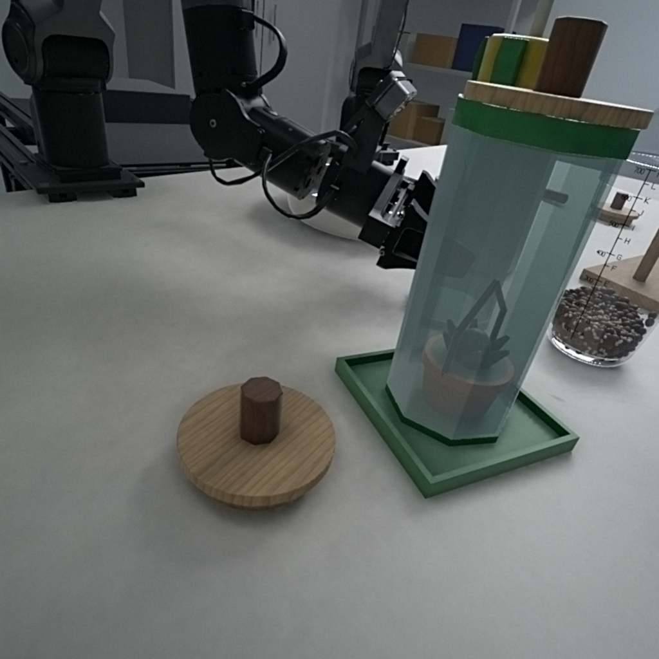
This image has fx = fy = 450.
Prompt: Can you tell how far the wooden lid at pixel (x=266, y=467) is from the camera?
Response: about 9 inches

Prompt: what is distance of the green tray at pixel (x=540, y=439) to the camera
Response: about 11 inches

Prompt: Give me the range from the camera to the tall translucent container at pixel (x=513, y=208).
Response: about 8 inches

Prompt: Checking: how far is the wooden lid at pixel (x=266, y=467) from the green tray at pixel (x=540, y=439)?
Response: about 7 inches

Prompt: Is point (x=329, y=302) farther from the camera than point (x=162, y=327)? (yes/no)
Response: yes

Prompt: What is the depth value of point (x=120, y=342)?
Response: about 13 inches

